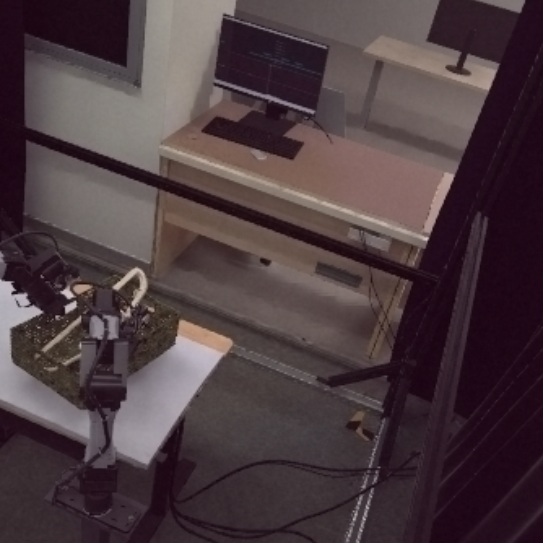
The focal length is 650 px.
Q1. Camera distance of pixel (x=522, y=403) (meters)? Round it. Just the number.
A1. 1.9

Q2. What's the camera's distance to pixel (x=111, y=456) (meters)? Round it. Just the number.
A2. 1.4

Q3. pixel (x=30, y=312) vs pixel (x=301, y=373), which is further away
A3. pixel (x=301, y=373)

